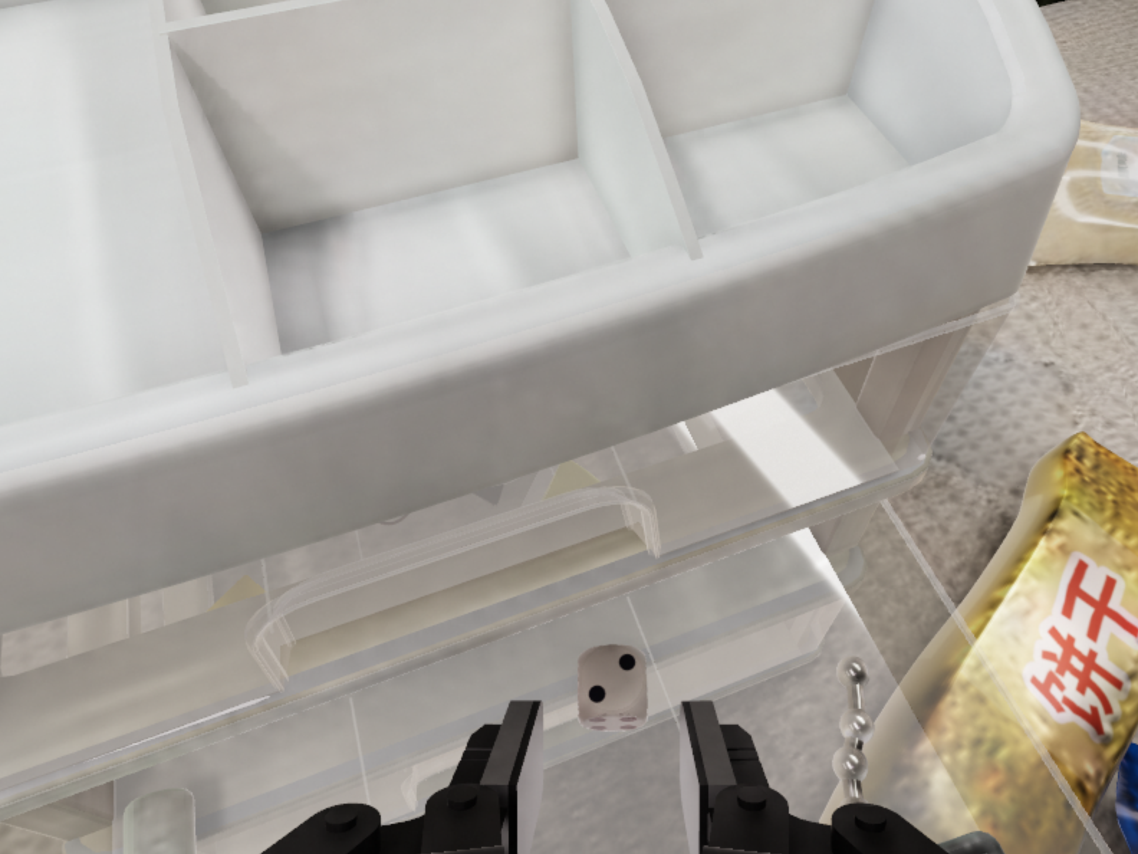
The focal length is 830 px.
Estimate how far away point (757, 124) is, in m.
0.158
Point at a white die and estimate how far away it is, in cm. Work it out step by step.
Pixel: (609, 698)
Endpoints: (612, 644), (612, 731)
Apparent span = 731 - 644 = 87 px
True span ~ 2.2 cm
Depth = focal length * true span / apparent span = 830 * 2.2 / 87 = 21.0 cm
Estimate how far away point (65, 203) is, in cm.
14.4
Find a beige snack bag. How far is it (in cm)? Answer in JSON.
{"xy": [1128, 183], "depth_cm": 40.4}
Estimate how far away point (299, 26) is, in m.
0.116
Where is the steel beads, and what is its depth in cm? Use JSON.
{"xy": [847, 769], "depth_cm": 19.6}
